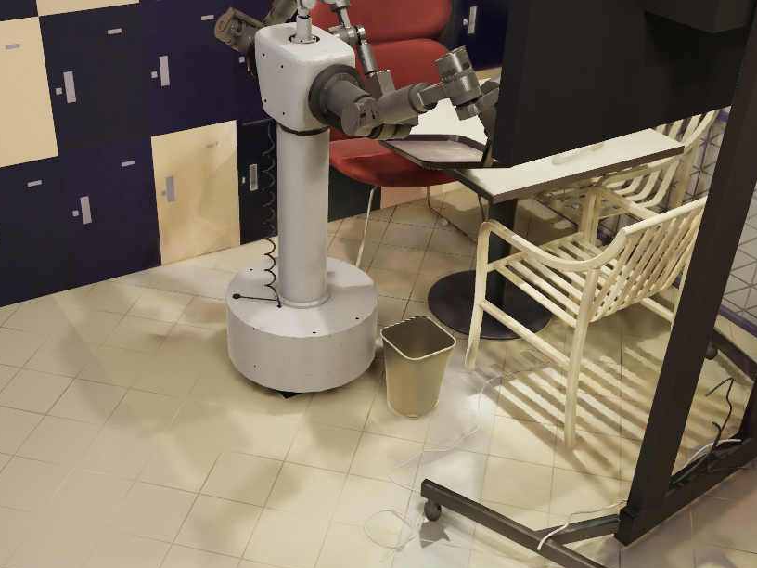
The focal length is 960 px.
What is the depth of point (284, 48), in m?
2.664
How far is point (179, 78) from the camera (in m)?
3.533
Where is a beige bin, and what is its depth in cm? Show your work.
Pixel: (425, 367)
Edge pixels: (416, 316), (426, 417)
Size in pixels = √((426 - 416)² + (417 - 316)²) = 101 px
True size ≈ 32.9 cm
Distance from the camera = focal length · true size / size in pixels = 960 · 32.9 / 101 = 312.7 cm
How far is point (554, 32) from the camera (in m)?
1.901
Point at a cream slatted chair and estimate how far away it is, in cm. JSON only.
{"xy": [638, 295], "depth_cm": 299.1}
